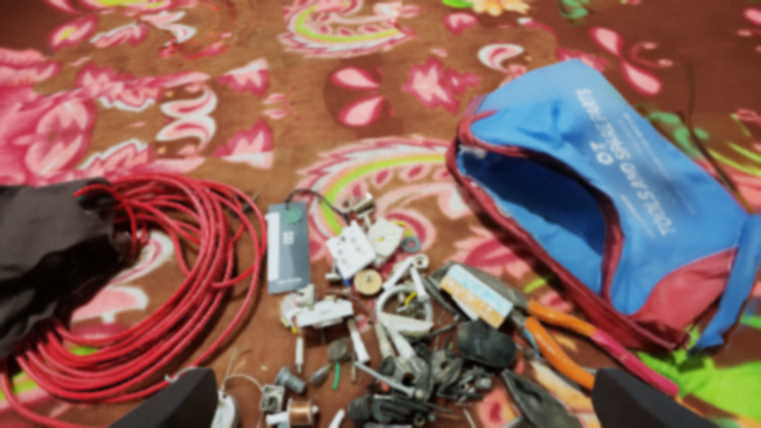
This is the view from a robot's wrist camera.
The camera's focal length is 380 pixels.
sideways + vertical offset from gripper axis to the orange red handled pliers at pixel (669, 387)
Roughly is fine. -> You'd move 9 inches right and 7 inches down.
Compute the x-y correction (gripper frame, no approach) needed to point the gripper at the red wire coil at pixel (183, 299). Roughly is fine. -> Move 8 inches left and 5 inches down.
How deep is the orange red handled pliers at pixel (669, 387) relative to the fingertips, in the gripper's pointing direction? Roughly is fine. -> Roughly 8 inches ahead of the tips.
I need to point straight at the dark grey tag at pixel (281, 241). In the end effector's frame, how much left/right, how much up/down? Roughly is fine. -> You'd move 4 inches left and 3 inches down.
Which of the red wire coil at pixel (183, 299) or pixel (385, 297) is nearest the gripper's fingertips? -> Pixel (385, 297) — that one's closer.
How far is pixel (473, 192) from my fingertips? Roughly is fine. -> Close to 14 inches.
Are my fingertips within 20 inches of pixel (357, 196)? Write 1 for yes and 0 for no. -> 1
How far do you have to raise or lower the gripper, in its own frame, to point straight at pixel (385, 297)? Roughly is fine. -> It's 5 inches down in the gripper's frame.
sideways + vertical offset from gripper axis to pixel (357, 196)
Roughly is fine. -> Go 1 inch left and 2 inches down.
